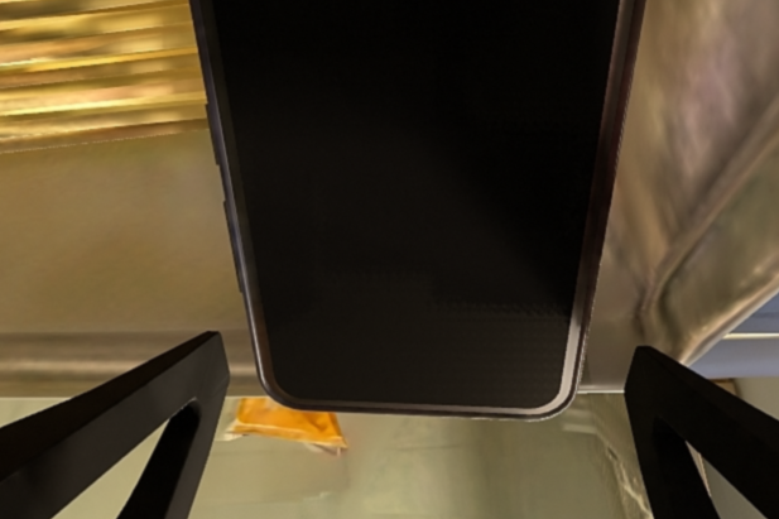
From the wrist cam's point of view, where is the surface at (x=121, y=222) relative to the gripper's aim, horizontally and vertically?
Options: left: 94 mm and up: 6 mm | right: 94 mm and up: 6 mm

left: 94 mm and up: 6 mm

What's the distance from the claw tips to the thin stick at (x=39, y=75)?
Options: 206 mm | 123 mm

123 mm

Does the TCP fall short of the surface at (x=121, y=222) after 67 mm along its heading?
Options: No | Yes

No

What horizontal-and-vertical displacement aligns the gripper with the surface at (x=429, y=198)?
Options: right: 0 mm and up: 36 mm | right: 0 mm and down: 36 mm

right: 0 mm and up: 36 mm

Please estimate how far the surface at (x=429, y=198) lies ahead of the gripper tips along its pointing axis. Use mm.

7 mm

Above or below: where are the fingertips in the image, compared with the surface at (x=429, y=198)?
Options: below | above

below

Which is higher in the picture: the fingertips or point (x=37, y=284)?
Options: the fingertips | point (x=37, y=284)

point (x=37, y=284)

